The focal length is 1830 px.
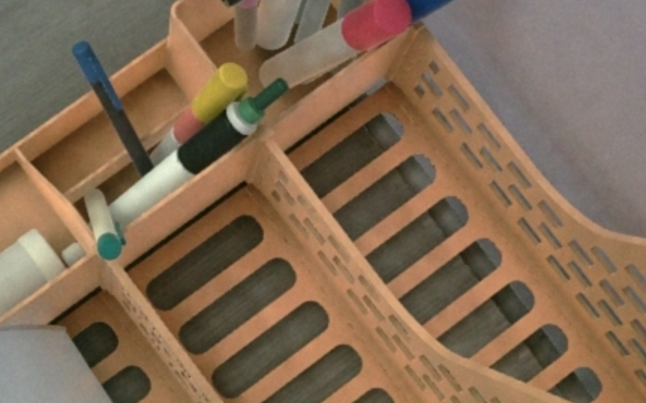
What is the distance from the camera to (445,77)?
77.0cm

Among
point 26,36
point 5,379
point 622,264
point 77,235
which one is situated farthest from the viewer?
point 26,36

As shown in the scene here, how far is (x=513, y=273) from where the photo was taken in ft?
2.72

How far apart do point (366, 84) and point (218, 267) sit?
106 millimetres

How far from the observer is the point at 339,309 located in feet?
2.67

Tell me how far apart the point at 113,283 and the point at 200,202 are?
5.5cm

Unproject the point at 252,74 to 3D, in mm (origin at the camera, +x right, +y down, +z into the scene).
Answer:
(-32, -58, 836)

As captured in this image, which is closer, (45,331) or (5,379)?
(5,379)

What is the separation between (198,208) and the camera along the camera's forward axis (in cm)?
81.0

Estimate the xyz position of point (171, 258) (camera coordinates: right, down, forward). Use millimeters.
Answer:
(-67, 25, 814)

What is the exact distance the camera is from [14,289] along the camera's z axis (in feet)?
2.48

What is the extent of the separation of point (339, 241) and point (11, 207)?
0.15m

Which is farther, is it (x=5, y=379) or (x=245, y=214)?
(x=245, y=214)

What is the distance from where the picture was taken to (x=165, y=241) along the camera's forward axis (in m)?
0.82

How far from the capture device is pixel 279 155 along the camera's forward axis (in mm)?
743

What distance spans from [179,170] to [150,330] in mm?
69

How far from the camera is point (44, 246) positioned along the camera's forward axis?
29.94 inches
